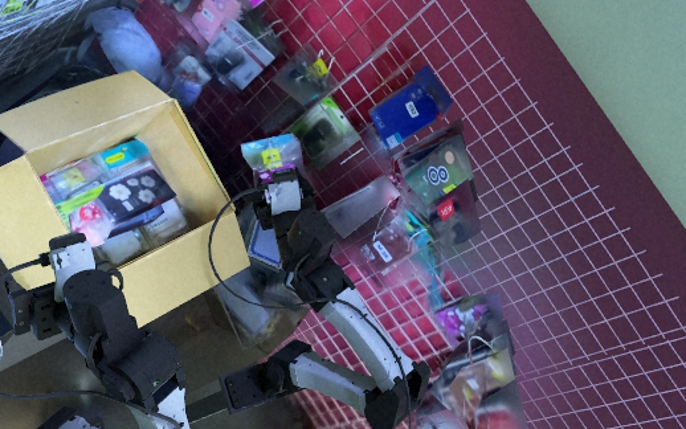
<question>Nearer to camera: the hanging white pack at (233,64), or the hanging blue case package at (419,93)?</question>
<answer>hanging blue case package</answer>
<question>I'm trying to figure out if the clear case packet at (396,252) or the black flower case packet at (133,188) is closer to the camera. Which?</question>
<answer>black flower case packet</answer>
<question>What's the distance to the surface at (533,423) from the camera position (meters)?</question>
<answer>1.9</answer>
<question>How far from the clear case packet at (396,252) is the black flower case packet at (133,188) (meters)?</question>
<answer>0.6</answer>
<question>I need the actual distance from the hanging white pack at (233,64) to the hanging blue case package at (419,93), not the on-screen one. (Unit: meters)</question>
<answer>0.5</answer>
